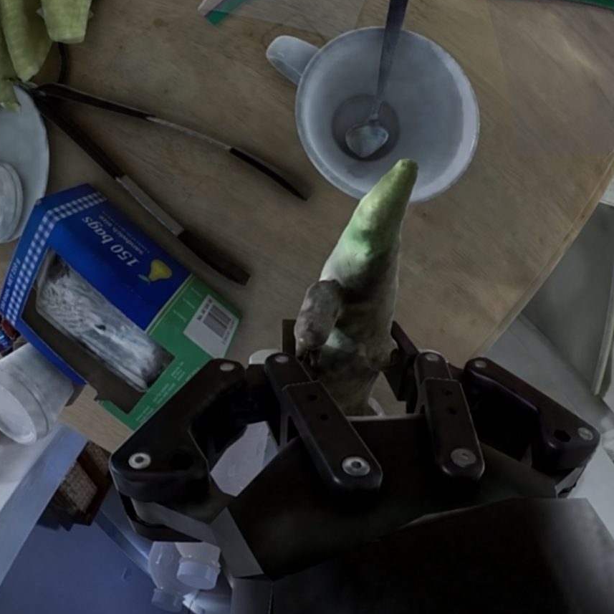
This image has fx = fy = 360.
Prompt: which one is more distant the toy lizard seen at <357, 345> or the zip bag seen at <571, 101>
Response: It's the zip bag.

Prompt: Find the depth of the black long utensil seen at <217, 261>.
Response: It's 28.8 centimeters away.

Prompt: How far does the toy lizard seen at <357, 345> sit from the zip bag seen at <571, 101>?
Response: 30.7 centimeters or so.

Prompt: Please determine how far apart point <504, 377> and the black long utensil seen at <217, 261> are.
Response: I'd say 23.3 centimeters.

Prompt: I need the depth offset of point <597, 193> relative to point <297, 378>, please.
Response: Around 15.3 centimeters, I think.

